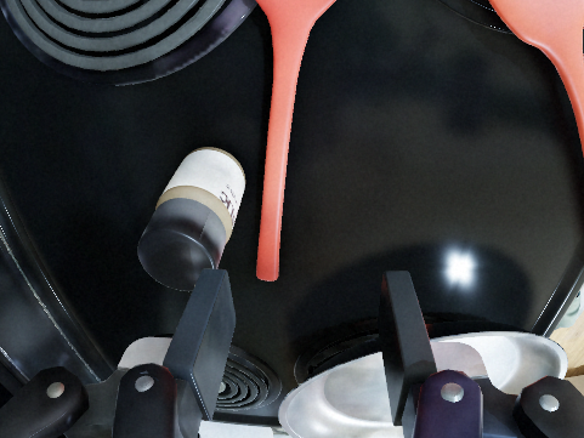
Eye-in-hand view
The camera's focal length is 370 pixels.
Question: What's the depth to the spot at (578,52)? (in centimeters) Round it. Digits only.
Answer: 14

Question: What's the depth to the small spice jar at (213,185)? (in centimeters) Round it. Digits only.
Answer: 19

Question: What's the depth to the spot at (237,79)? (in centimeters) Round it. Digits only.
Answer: 20

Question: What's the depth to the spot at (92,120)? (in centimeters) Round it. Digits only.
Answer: 22

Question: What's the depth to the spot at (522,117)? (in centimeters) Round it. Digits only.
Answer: 19

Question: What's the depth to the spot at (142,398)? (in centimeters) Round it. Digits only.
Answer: 6

